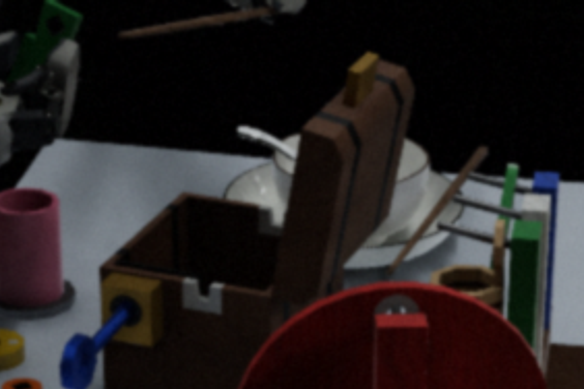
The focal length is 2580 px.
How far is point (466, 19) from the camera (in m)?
3.065
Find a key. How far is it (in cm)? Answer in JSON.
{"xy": [73, 352], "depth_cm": 154.6}
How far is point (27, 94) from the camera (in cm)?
161.0
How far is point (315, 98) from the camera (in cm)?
317.0
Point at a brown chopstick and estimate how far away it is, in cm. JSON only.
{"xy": [141, 32], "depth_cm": 171.8}
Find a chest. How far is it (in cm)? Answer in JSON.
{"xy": [212, 274], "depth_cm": 175.5}
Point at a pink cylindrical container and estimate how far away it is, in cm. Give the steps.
Location: (27, 298)
Opposite edges: (30, 188), (30, 320)
Span in pixels = 320 - 188 = 132 px
Real span: about 9.3 cm
Distance from the camera = focal length * real span / span in pixels = 2580 * 9.3 / 132 = 181.8 cm
